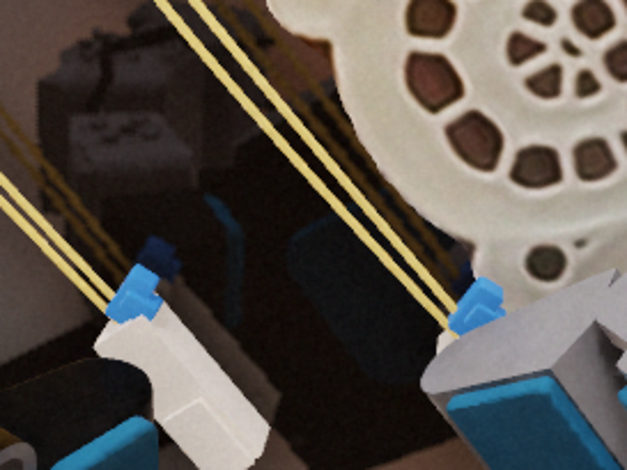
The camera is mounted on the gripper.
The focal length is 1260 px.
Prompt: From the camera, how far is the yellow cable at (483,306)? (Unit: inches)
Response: 7.3 inches.

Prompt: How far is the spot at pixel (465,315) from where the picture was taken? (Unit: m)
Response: 0.186 metres.

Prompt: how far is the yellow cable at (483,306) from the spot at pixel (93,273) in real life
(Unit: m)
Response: 0.060 metres.

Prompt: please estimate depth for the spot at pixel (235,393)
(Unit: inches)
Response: 8.0 inches.

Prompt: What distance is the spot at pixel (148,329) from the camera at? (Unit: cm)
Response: 19.3 centimetres.

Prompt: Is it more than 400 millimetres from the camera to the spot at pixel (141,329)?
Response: No.

